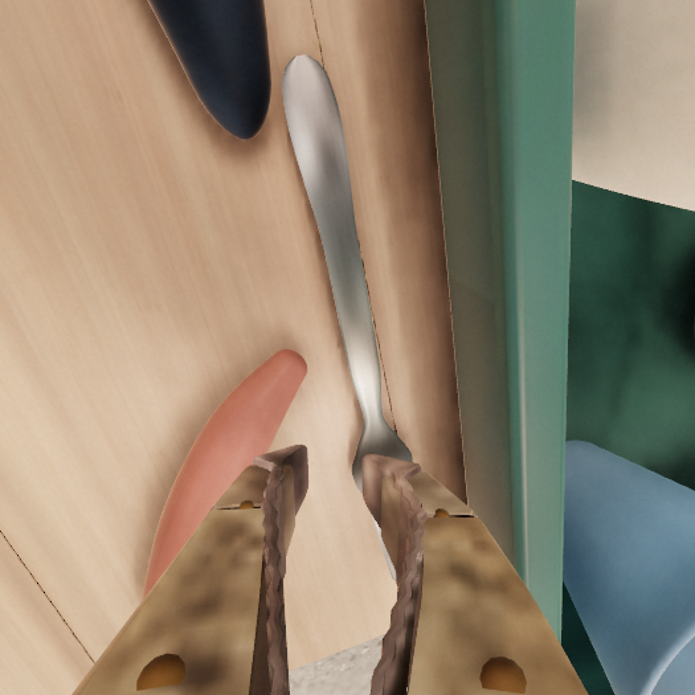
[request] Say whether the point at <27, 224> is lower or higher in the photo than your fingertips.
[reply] higher
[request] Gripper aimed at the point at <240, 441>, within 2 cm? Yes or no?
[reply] no
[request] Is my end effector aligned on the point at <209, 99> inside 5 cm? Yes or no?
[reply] no
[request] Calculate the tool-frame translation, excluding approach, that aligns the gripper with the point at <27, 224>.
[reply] left by 9.3 cm and up by 7.3 cm
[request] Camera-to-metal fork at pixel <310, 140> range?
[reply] 13.9 cm
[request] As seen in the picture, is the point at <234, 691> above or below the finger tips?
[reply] below
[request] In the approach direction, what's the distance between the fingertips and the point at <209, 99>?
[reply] 1.4 cm
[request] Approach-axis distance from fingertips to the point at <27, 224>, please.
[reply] 1.9 cm
